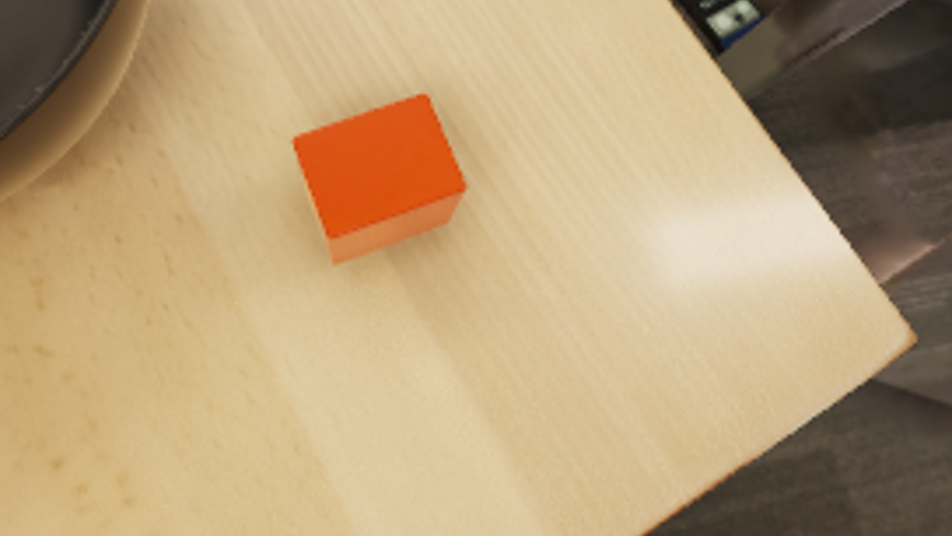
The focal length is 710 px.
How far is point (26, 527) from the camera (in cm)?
17.7
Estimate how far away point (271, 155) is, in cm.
21.0
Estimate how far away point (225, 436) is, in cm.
18.7
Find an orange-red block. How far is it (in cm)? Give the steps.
Position in the image: (379, 169)
Opposite edges: (309, 202), (450, 150)
Apparent size = √((450 − 309)² + (202 − 150)²) = 150 px
Actual size ≈ 3.7 cm
Depth = focal length × actual size / apparent size = 710 × 3.7 / 150 = 17.5 cm
